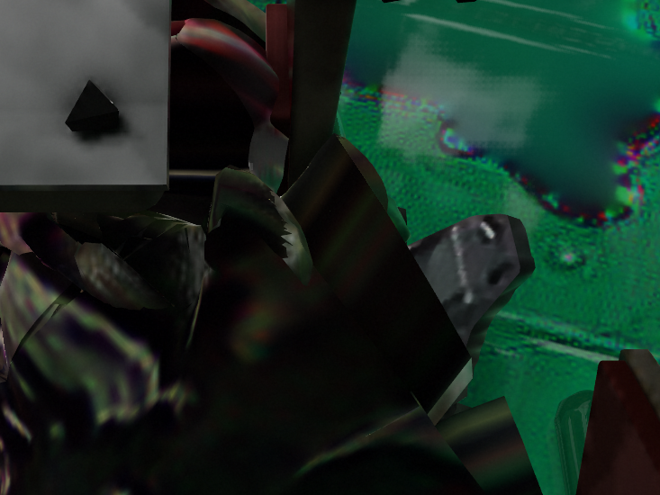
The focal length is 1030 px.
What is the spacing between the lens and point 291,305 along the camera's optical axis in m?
0.10

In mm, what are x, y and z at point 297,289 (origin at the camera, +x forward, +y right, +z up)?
(105, -3, -4)

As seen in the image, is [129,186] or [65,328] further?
[65,328]

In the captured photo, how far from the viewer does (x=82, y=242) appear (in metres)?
0.10

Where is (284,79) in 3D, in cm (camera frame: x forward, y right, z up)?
(14.0, -0.6, 2.3)

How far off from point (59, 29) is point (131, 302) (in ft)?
0.11

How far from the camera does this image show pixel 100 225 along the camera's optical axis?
0.10 m

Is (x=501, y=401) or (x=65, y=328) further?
(x=501, y=401)

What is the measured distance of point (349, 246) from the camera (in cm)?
12.9

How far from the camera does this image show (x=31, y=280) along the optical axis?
10.8 cm

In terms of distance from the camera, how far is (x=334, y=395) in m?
0.11

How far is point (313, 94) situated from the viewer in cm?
13.1

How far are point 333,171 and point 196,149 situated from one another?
18mm

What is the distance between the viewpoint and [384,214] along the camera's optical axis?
0.430ft

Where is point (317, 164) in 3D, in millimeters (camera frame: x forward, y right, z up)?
(130, -2, 10)

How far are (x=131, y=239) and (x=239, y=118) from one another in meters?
0.03

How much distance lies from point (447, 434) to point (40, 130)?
7.4 cm

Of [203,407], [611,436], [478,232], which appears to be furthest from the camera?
[478,232]

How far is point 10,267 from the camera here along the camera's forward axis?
0.11m

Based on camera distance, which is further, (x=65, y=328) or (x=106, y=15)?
(x=65, y=328)

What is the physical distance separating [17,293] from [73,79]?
4.0cm

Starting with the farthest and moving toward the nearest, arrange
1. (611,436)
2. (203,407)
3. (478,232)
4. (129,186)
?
(478,232) > (611,436) > (203,407) > (129,186)
